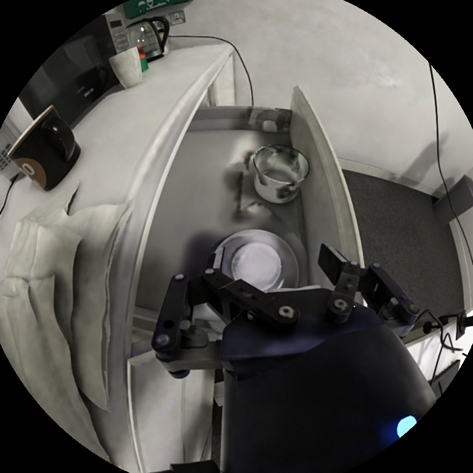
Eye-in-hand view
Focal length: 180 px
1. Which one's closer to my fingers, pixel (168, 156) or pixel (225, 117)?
pixel (168, 156)
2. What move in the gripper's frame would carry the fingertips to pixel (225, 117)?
0.072 m left, 0.230 m up and 0.374 m forward
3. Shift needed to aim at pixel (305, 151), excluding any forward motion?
0.105 m right and 0.118 m up
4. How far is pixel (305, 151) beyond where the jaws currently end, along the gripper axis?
around 0.216 m
